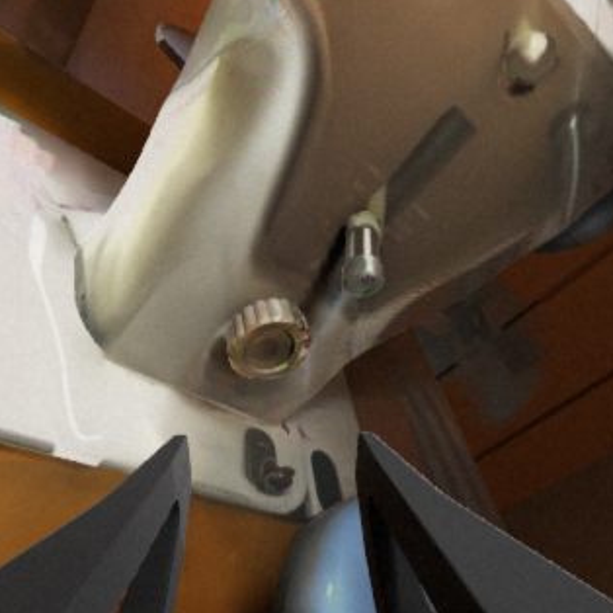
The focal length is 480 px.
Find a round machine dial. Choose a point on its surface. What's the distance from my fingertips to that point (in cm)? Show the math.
Where the fingertips would meet: pixel (273, 454), depth: about 11.5 cm
Round machine dial: pixel (264, 350), depth: about 16.4 cm
Forward = object depth - fingertip depth = 16.4 - 11.5 = 4.9 cm
Right of the fingertips: about -0.4 cm
Down from the fingertips: about -2.1 cm
Straight-line distance = sqrt(forward^2 + right^2 + down^2) = sqrt(4.9^2 + (-0.4)^2 + (-2.1)^2) = 5.3 cm
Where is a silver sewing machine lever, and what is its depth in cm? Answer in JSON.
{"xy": [358, 237], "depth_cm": 13.9}
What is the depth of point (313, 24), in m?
0.117
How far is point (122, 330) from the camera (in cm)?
17.4
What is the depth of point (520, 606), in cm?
5.2
